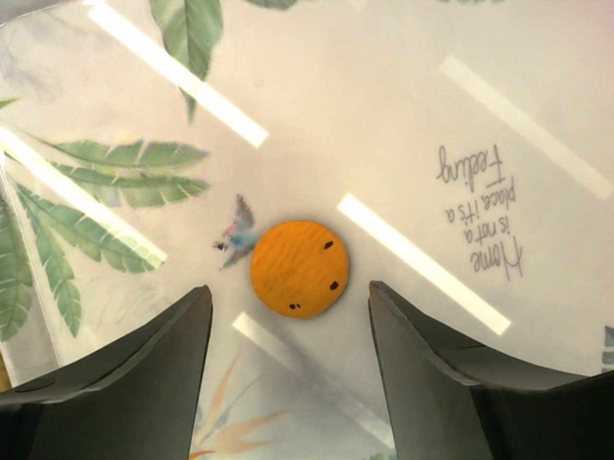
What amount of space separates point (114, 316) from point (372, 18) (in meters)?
0.175

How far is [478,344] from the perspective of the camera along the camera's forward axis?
8.6 cm

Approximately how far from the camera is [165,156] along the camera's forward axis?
179 mm

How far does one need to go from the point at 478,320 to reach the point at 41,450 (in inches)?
6.65

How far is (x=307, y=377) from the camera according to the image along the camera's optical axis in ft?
0.602

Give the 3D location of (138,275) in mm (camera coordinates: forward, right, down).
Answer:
(182, -76, 21)

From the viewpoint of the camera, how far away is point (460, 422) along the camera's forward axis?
6.6 cm

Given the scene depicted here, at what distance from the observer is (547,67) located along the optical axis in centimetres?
17.3

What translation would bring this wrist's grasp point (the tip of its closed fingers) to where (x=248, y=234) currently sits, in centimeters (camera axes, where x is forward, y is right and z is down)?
(3.8, -2.0, -1.5)

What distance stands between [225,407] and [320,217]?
0.097 metres

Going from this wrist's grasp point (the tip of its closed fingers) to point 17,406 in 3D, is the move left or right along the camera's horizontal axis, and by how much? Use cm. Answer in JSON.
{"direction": "left", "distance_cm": 3.3}

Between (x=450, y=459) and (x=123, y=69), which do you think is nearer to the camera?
(x=450, y=459)

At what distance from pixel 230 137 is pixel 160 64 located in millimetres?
44

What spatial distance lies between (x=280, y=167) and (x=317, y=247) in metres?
0.039

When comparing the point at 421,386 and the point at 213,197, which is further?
the point at 213,197

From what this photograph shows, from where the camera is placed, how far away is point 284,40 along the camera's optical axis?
0.574 ft

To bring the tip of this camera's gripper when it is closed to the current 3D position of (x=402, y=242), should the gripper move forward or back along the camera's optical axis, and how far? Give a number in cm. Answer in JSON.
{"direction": "forward", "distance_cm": 3.6}

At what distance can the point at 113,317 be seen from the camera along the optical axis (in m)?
0.184

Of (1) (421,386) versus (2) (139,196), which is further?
(2) (139,196)

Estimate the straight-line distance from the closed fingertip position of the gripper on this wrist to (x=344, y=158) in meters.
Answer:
0.064

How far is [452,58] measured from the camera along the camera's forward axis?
17.4cm

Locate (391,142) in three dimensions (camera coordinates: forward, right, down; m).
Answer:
(0.176, 0.037, -0.038)

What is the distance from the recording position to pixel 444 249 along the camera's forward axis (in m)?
0.179

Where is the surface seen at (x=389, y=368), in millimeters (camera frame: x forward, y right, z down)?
(119, 24, 41)

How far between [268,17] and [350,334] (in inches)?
5.66
